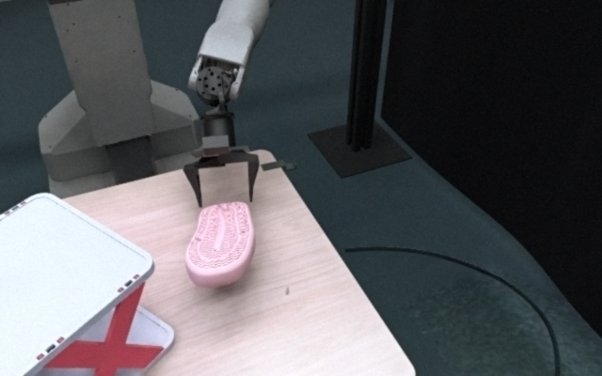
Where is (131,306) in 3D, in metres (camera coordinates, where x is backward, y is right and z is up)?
(-0.649, -0.211, -0.148)

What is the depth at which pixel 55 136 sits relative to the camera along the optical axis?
5.119 ft

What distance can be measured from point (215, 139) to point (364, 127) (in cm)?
128.7

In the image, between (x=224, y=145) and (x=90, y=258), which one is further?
(x=224, y=145)

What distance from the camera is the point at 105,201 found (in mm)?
1008

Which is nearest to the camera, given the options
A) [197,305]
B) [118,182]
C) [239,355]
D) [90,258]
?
[90,258]

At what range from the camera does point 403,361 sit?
74.9cm

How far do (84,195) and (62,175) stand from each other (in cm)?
65.2

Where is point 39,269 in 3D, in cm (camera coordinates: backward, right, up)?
(-65.4, -32.8, -10.2)

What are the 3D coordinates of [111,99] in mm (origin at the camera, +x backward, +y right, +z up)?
(-1335, -485, 227)

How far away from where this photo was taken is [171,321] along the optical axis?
798 millimetres

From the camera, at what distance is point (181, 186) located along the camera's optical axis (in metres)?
1.04

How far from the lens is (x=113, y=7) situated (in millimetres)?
1204

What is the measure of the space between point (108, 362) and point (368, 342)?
36.0 centimetres

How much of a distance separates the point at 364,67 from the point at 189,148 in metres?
0.69

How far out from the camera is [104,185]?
5.251 ft

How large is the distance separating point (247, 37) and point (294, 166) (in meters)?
0.28

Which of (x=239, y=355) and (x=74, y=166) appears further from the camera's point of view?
(x=74, y=166)

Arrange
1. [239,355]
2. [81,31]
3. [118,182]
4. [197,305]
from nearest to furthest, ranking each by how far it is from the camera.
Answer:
[239,355]
[197,305]
[81,31]
[118,182]

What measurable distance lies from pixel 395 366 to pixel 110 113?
0.99 meters

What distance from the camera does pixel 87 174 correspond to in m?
1.63

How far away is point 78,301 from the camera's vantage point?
61.7 centimetres
